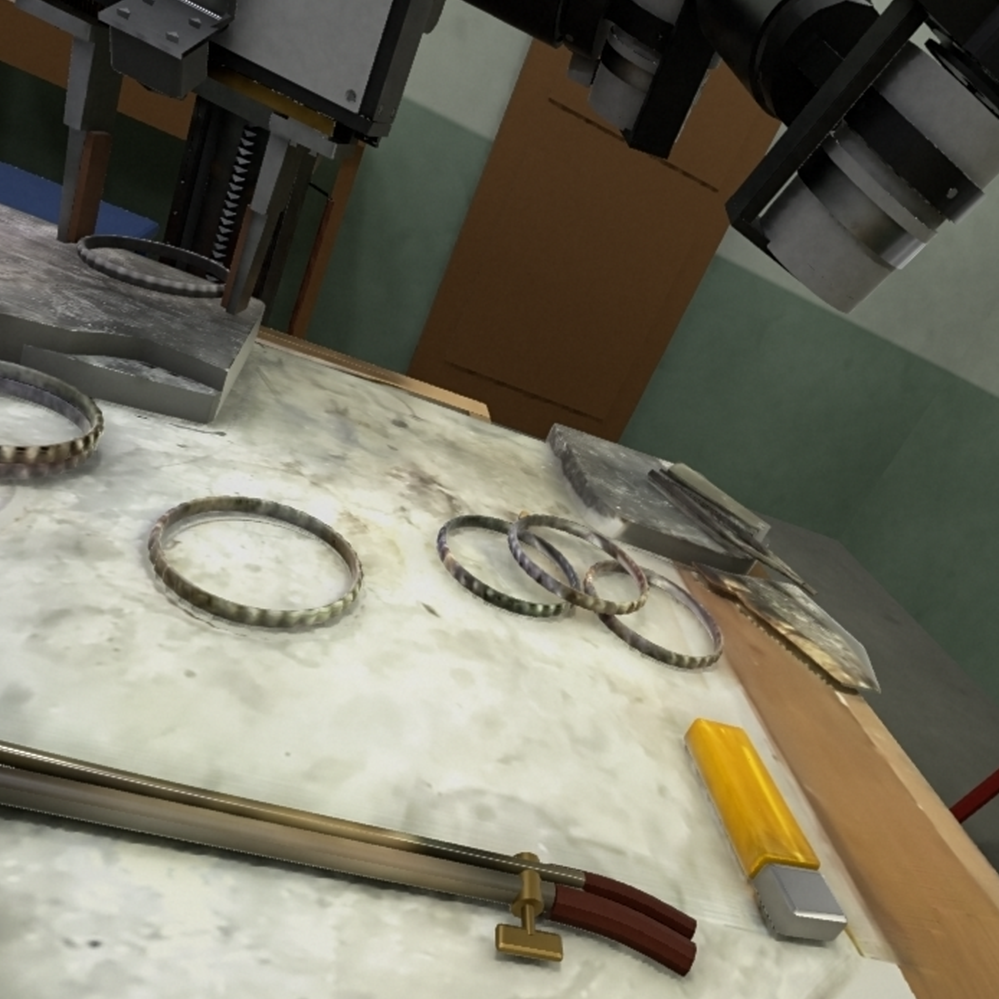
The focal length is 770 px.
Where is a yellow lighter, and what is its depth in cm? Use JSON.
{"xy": [812, 907], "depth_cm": 20.5}
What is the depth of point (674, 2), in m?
0.651
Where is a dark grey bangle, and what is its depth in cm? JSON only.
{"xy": [94, 243], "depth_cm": 33.7}
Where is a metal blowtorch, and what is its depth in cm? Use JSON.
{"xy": [200, 821], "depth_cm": 15.3}
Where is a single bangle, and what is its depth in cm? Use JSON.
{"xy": [216, 504], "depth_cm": 25.7}
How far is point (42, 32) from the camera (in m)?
1.497
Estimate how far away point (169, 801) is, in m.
0.154
